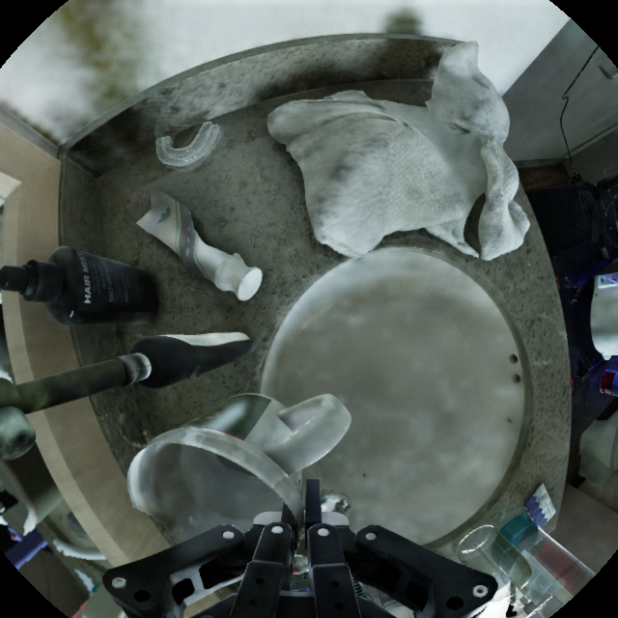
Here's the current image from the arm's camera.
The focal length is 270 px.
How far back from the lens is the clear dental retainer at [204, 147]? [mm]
~249 mm
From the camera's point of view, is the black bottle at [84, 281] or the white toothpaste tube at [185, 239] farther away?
the white toothpaste tube
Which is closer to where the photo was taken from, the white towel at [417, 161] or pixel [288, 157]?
the white towel at [417, 161]
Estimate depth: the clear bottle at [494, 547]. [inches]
~7.7 in
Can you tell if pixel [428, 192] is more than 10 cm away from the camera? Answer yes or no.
yes
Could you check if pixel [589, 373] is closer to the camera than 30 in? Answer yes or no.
yes
